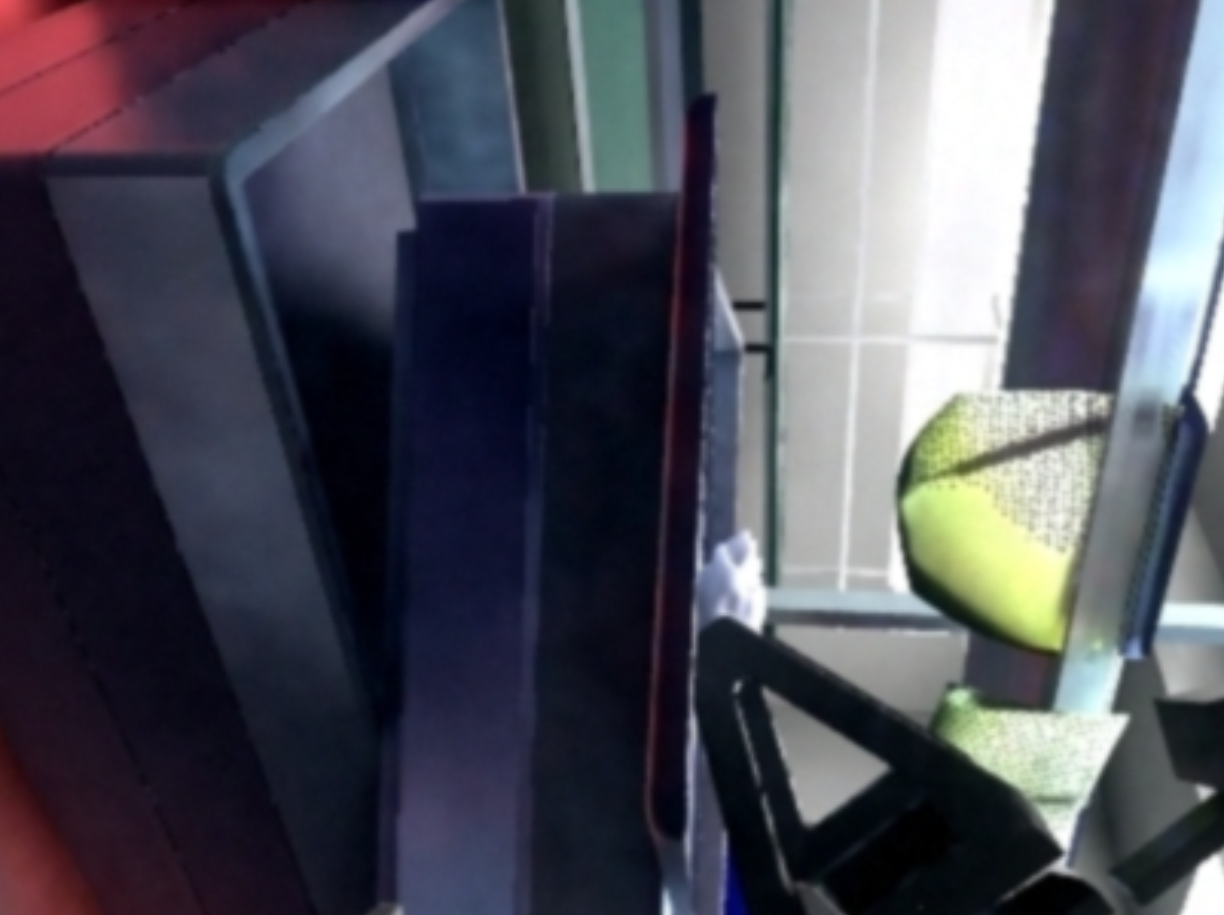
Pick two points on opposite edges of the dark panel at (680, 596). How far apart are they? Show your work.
Real size ≈ 16.8 cm
Endpoints: (669, 902), (700, 94)
Size in the image = √((700 - 669)² + (902 - 94)²) = 809 px
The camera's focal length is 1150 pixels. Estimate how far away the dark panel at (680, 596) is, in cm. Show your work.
Distance from the camera = focal length · real size / size in the image = 1150 · 16.8 / 809 = 23.9 cm
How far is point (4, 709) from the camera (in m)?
0.321
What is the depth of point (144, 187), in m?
0.222
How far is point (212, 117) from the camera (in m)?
0.239
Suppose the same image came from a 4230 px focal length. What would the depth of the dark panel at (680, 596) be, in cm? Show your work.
Distance from the camera = focal length · real size / size in the image = 4230 · 16.8 / 809 = 87.8 cm
